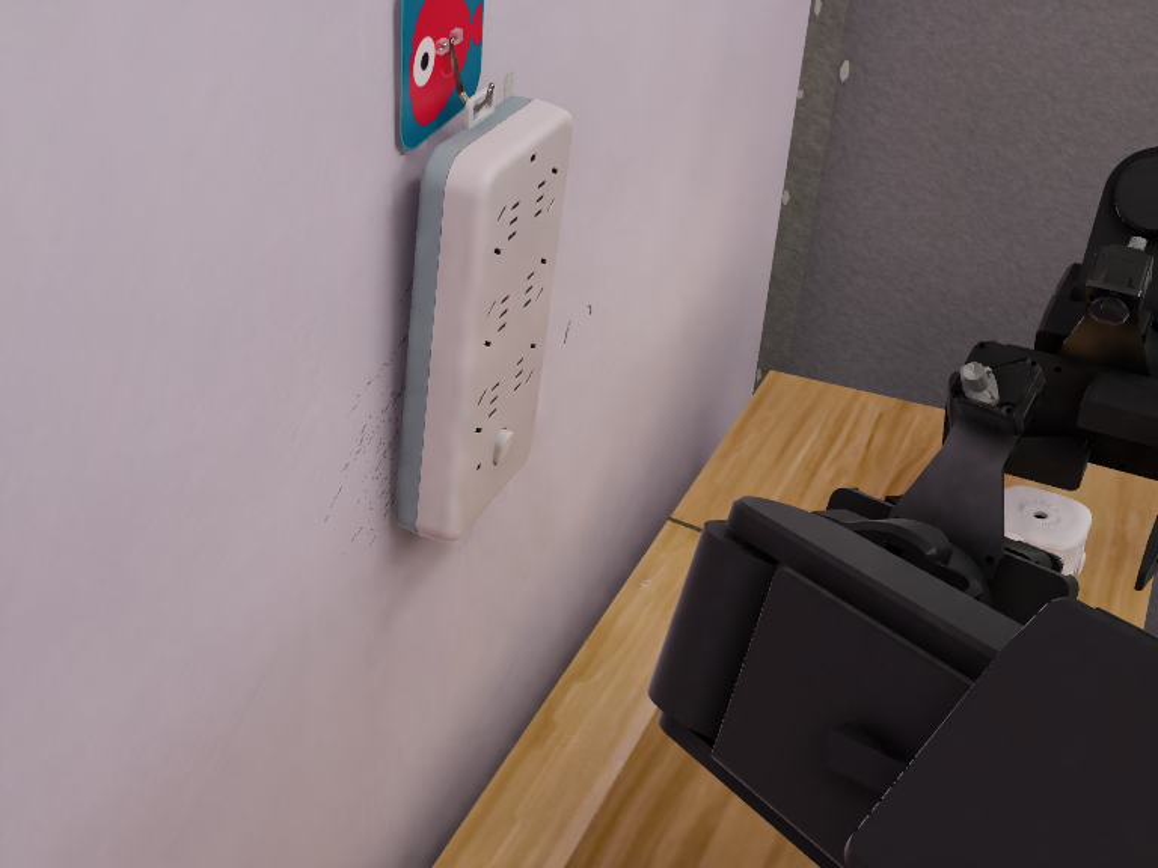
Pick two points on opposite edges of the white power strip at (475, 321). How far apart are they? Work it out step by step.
Actual size ≈ 18.3 cm
Edge pixels: (447, 542), (504, 101)
Size in the image = sqrt((504 - 447)^2 + (542 - 101)^2) = 445 px
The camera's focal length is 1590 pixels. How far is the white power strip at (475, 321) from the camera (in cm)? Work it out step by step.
Distance = focal length * actual size / size in the image = 1590 * 18.3 / 445 = 65.4 cm
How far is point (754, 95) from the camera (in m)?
1.162
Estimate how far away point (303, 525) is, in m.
0.601
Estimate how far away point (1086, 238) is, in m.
1.288
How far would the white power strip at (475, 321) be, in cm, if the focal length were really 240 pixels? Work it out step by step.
Distance = focal length * actual size / size in the image = 240 * 18.3 / 445 = 9.9 cm
